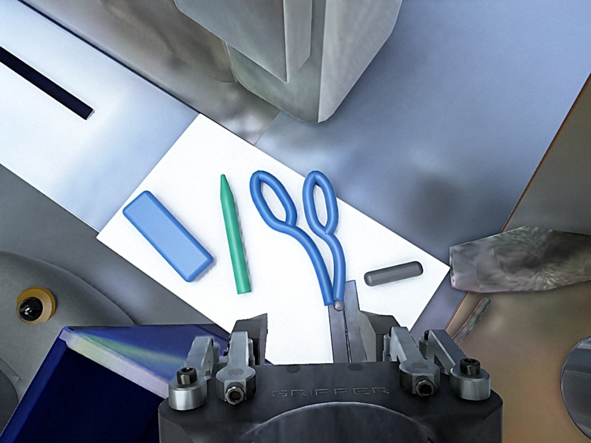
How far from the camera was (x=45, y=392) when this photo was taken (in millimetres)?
315

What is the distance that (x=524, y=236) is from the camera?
0.269 m

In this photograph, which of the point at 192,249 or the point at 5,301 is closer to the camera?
the point at 192,249

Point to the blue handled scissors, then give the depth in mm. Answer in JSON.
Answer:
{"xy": [342, 300], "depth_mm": 257}

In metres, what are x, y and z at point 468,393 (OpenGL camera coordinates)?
(0.046, -0.045, -0.110)

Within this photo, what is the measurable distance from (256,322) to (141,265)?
12.0 cm

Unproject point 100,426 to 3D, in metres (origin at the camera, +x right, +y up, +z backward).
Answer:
(-0.210, -0.221, -0.450)

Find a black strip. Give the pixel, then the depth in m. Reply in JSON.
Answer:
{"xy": [47, 86], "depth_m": 0.310}

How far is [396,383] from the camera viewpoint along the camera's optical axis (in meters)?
0.122

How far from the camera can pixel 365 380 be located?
124 millimetres

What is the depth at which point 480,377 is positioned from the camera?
0.110 meters

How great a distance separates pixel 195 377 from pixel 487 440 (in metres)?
0.076

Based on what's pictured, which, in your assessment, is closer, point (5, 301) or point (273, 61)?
point (273, 61)

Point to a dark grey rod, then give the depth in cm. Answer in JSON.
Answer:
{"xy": [387, 275], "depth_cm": 25.8}

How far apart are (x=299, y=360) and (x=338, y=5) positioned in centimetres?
19.5

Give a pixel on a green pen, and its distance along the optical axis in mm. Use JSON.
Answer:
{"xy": [232, 231], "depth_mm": 268}

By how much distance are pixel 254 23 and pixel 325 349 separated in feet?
0.607

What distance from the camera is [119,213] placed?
0.282 m

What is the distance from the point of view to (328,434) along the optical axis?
0.248ft

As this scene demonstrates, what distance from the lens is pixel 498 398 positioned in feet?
0.367

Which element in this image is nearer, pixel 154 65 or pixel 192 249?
pixel 192 249
